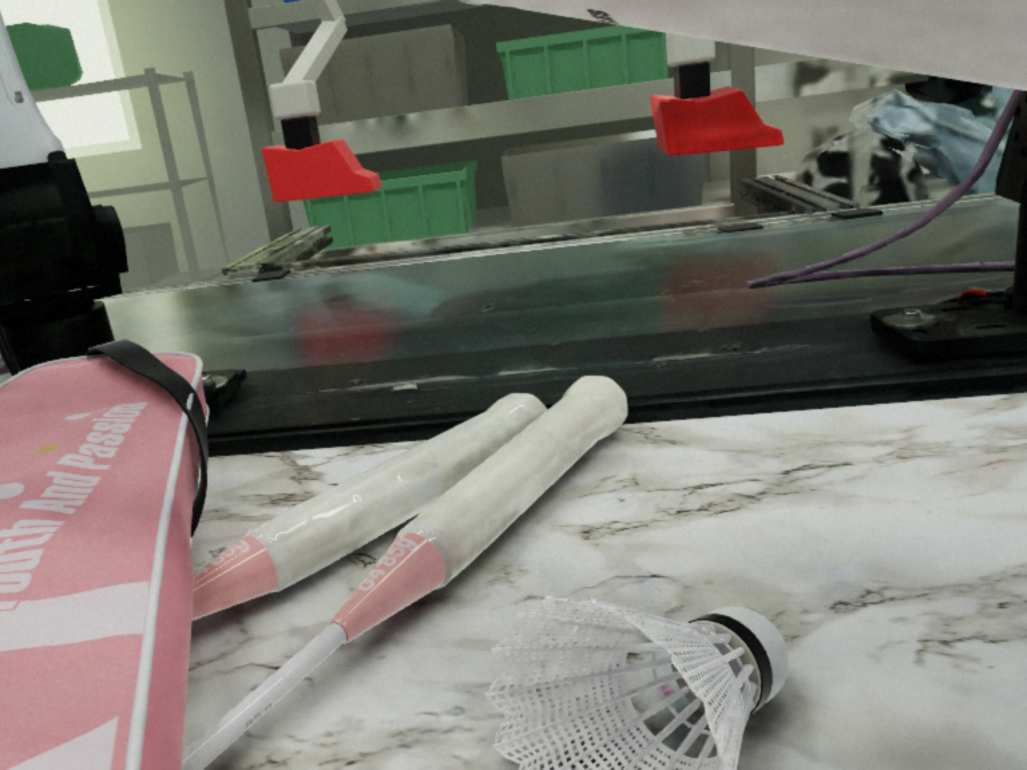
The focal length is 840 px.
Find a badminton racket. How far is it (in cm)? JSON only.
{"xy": [583, 409], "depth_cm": 39.1}
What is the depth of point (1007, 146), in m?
0.459
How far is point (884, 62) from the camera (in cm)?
16.0
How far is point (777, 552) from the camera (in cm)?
30.1
